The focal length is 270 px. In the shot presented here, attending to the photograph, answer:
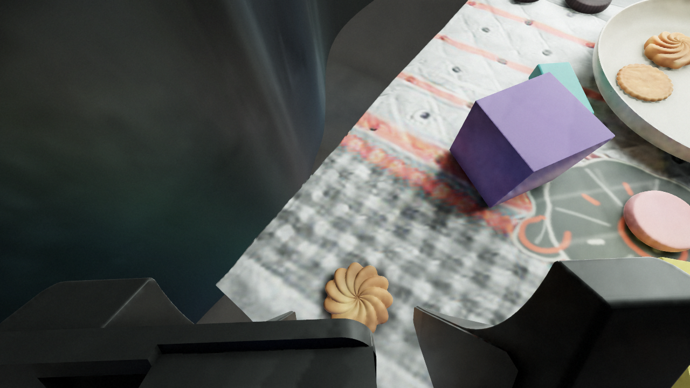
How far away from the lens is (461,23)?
30.2cm

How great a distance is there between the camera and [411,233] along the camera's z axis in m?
0.21

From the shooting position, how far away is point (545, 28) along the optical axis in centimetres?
29.1

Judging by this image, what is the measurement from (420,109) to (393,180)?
0.08 metres

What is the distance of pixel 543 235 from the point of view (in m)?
0.20

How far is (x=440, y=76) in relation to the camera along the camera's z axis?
0.892 feet

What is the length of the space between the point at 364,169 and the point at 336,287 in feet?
0.33

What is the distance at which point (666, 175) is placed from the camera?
218 millimetres

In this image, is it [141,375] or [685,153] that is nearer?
[141,375]

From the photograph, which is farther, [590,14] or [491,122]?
[590,14]

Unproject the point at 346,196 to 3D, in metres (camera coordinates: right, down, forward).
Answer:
(0.002, 0.002, 0.226)

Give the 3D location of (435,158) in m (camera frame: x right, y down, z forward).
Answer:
(0.077, -0.030, 0.234)

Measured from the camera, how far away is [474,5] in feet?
1.03

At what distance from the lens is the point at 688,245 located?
0.19 metres

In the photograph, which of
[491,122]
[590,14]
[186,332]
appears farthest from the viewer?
[590,14]

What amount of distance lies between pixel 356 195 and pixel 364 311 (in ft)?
0.29

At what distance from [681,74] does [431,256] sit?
0.30 meters

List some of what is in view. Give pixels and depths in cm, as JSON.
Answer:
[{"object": "purple cube", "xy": [497, 135], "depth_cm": 17.6}, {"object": "pink cookie", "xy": [654, 209], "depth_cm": 19.9}, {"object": "round cookie", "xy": [642, 75], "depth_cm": 25.0}, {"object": "swirl cookie", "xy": [347, 291], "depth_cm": 18.9}]
